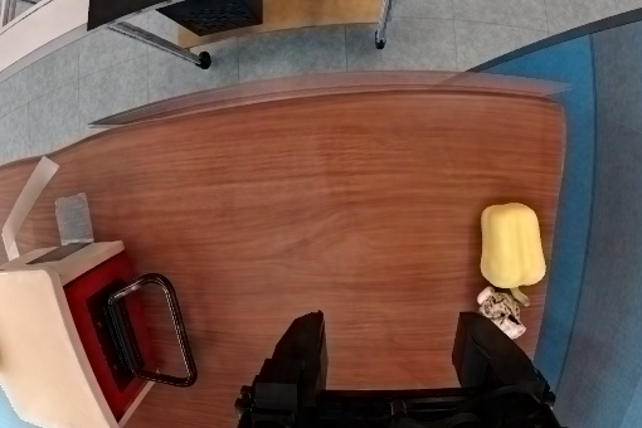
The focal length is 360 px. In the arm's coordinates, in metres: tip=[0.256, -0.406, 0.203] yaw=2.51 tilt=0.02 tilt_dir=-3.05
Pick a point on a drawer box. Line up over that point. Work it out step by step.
Drawer box: pixel (33, 345)
Where the gripper would land: (376, 246)
Offset right in the image ~ -0.255 m
Offset up in the image ~ -0.041 m
Image right, in the arm's axes = (cos(yaw), sin(yaw)) = (cos(2.51), sin(2.51)) = (-0.807, 0.590)
Image up, in the arm's axes = (-sin(yaw), cos(yaw)) = (-0.590, -0.807)
Move = offset right * image right + offset up * image up = -0.255 * (-0.807, 0.590) + (-0.041) * (-0.590, -0.807) = (0.230, -0.117) m
Goal = tip + move = (0.256, -0.406) + (0.230, -0.117) = (0.486, -0.523) m
Distance to move = sqrt(0.230**2 + (-0.117)**2) = 0.258 m
Lined up already (within 0.02 m)? 0.258 >= 0.02, so no
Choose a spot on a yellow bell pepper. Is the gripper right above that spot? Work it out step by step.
Yellow bell pepper: pixel (518, 248)
Where the gripper would land: (376, 246)
Offset right in the image ~ 0.094 m
Offset up in the image ~ 0.010 m
Image right, in the arm's axes = (cos(yaw), sin(yaw)) = (cos(2.51), sin(2.51)) = (-0.807, 0.590)
Image up, in the arm's axes = (-sin(yaw), cos(yaw)) = (-0.590, -0.807)
Move = offset right * image right + offset up * image up = 0.094 * (-0.807, 0.590) + 0.010 * (-0.590, -0.807) = (-0.082, 0.047) m
Goal = tip + move = (0.256, -0.406) + (-0.082, 0.047) = (0.174, -0.359) m
Distance to move = sqrt((-0.082)**2 + 0.047**2) = 0.095 m
Lined up (within 0.02 m)? 0.095 >= 0.02, so no
